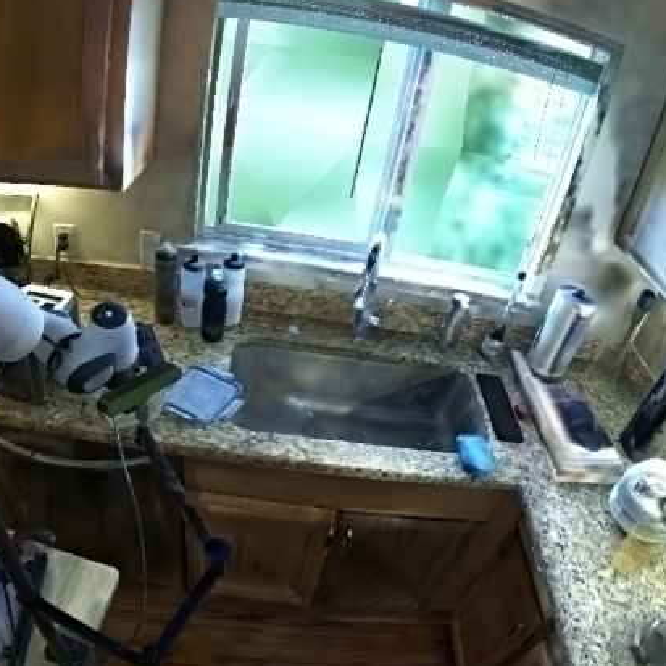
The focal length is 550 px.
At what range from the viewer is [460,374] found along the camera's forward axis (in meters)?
1.710

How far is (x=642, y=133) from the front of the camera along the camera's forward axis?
1441mm

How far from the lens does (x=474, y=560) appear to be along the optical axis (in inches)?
63.63

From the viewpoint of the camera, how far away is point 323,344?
1680mm

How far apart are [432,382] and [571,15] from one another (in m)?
1.232

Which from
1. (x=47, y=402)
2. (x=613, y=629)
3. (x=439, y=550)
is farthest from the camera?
(x=439, y=550)

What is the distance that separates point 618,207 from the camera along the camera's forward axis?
1588mm

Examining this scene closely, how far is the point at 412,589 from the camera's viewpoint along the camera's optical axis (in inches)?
66.24

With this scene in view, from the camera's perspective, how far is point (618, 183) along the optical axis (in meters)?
1.540

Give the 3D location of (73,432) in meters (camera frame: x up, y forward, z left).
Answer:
(-0.240, 1.206, 0.629)

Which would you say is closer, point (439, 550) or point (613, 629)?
point (613, 629)

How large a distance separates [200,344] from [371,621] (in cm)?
121.6

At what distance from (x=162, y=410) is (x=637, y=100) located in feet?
5.357

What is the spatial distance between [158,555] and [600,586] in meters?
1.298

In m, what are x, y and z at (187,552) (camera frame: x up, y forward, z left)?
(-0.670, 1.537, 0.442)

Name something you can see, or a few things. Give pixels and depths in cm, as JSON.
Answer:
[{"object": "corner door", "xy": [502, 600], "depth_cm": 145.6}, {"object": "blue container lid", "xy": [210, 399], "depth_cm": 138.4}, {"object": "silver cylinder", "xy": [555, 326], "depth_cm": 162.8}]

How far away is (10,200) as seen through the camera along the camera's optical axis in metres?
1.522
